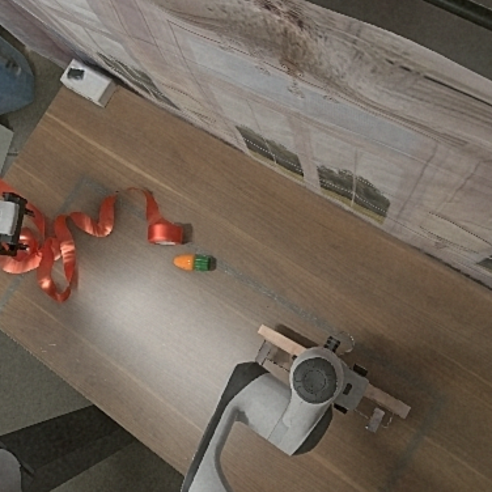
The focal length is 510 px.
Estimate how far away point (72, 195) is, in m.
1.403
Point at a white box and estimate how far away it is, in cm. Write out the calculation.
Position in the image: (101, 94)
Endpoints: (66, 70), (112, 96)
Apparent size = √((112 − 66)² + (96 − 70)²) = 53 px
Real size ≈ 14.4 cm
Depth = focal length × real size ÷ apparent size = 510 × 14.4 ÷ 53 = 138.6 cm
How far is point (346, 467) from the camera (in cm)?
114.0
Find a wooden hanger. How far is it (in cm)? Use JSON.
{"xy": [398, 406], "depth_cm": 107.4}
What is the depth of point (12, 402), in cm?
229.4
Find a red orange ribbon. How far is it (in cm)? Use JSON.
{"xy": [46, 261], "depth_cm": 137.0}
